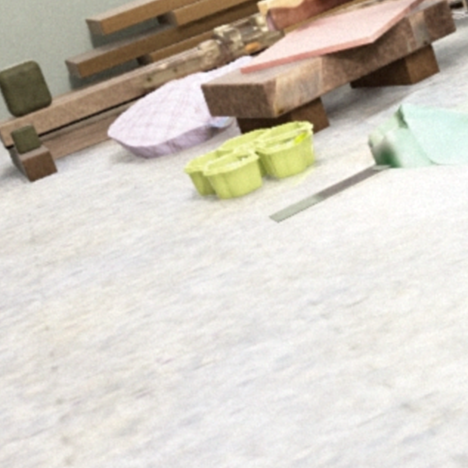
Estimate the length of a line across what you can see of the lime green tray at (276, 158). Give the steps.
Actual size ≈ 21.9 cm
Opposite edges: (193, 184), (312, 137)
Apparent size = √((312 - 193)² + (184 - 137)²) = 128 px
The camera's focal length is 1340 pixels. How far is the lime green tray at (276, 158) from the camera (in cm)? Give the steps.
Distance = focal length × actual size / apparent size = 1340 × 21.9 / 128 = 229.3 cm
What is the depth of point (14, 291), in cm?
208.1
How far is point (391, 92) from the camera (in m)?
2.601
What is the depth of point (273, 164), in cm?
219.9
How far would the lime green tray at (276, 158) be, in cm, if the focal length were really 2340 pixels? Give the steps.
Distance = focal length × actual size / apparent size = 2340 × 21.9 / 128 = 400.4 cm
